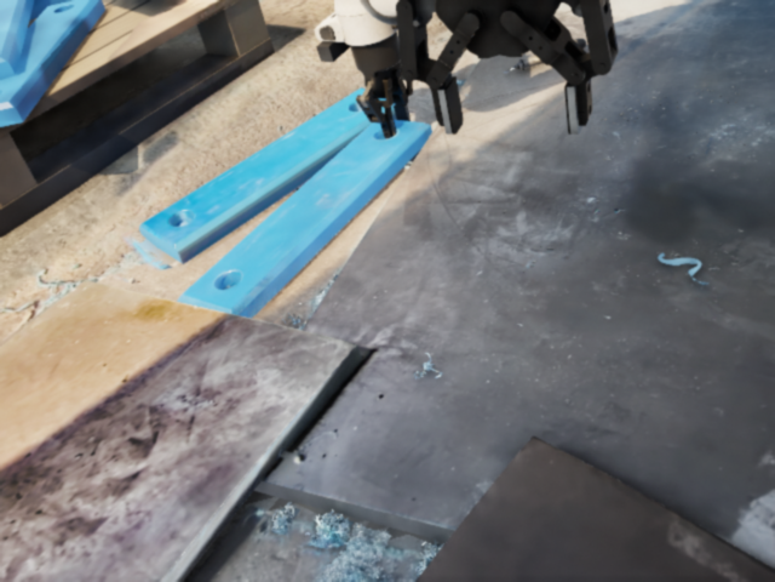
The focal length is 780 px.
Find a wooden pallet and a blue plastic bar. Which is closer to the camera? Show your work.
Wooden pallet: pixel (233, 47), depth ≈ 147.5 cm
Blue plastic bar: pixel (283, 256), depth ≈ 105.3 cm
Comparison: 105.3 < 147.5
Closer to the camera: blue plastic bar
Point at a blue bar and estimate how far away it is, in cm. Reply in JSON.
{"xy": [18, 97], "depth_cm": 113.6}
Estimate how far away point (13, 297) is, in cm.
112.1
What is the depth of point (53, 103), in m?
1.21
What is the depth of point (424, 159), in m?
1.19
